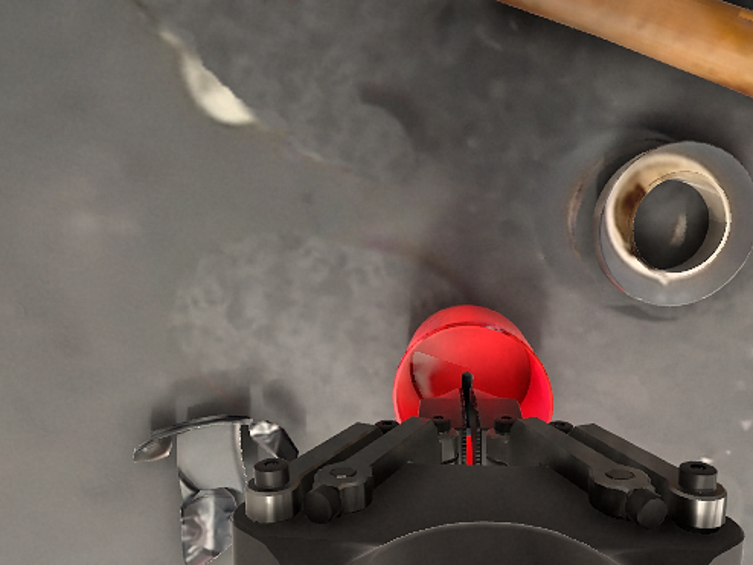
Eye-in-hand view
- the grey tape roll at [608, 236] measured width: 6.2 cm
